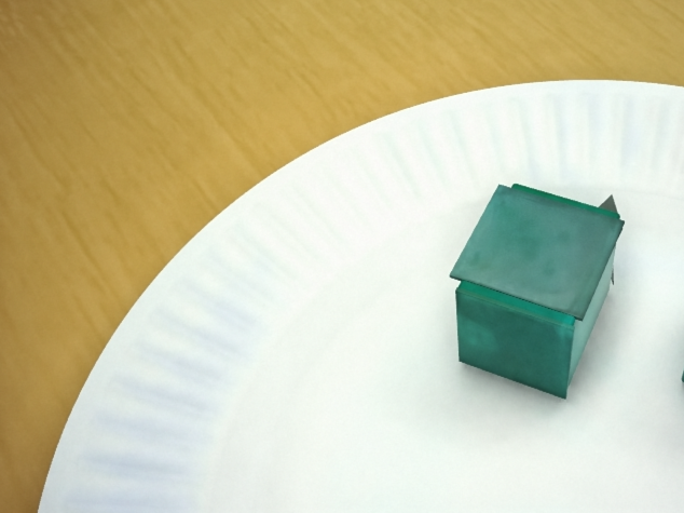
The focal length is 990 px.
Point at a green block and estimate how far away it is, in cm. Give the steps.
Position in the image: (544, 286)
Endpoints: (497, 374), (561, 196)
Size in pixels = sqrt((561 - 497)**2 + (374 - 196)**2) = 189 px
Actual size ~ 4.2 cm
Distance = focal length * actual size / size in pixels = 990 * 4.2 / 189 = 22.0 cm
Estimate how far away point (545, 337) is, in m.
0.20
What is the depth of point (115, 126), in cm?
29.0
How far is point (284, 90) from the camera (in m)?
0.29
